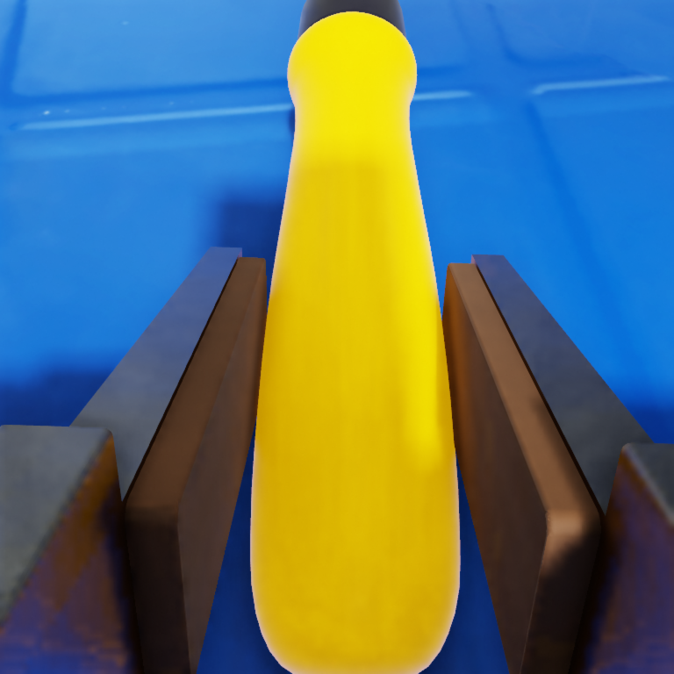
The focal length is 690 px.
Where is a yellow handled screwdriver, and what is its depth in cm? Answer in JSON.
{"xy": [333, 359], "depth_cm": 7.0}
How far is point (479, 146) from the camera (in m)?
0.142
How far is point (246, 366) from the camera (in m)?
0.067
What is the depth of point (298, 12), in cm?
16.8
